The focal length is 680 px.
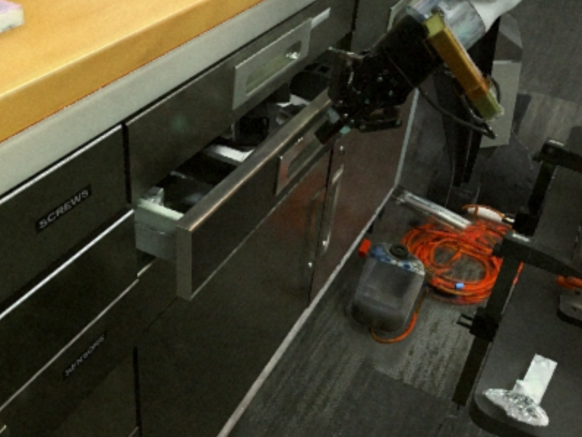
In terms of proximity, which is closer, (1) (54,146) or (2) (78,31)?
(1) (54,146)

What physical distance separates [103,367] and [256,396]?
2.690 ft

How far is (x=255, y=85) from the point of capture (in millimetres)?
808

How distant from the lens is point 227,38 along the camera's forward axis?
0.709 metres

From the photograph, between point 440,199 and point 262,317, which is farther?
point 440,199

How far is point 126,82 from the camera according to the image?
57.1 centimetres

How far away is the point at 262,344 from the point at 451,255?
0.886 metres

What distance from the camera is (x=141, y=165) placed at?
62.9 cm

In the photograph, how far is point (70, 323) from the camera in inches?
23.40

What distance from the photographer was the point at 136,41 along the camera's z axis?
56.7cm

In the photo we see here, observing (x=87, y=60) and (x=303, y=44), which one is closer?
(x=87, y=60)

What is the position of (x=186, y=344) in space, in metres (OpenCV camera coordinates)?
(-0.137, 0.165, 0.883)

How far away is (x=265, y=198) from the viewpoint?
0.781 meters

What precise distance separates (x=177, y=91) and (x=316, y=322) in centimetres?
108.3

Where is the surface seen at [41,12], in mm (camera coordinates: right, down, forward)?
(-213, -177, 578)

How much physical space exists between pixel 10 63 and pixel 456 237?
1556 mm

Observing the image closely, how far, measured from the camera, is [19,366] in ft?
1.791
